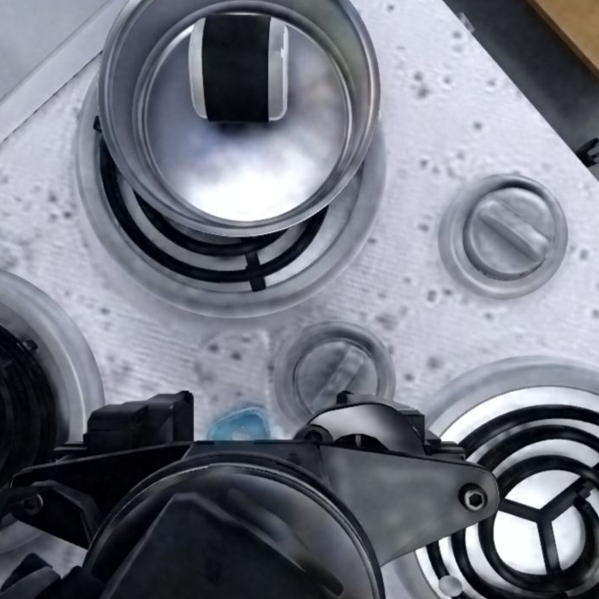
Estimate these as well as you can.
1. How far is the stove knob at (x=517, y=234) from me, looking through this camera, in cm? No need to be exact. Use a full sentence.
The stove knob at (x=517, y=234) lies at roughly 21 centimetres from the camera.
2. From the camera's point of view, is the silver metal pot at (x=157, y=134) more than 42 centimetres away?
No
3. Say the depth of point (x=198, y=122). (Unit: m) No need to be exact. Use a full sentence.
The depth of point (x=198, y=122) is 0.21 metres.
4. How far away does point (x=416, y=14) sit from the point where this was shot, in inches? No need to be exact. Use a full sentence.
Point (x=416, y=14) lies at roughly 9 inches from the camera.
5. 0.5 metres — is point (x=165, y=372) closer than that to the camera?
Yes
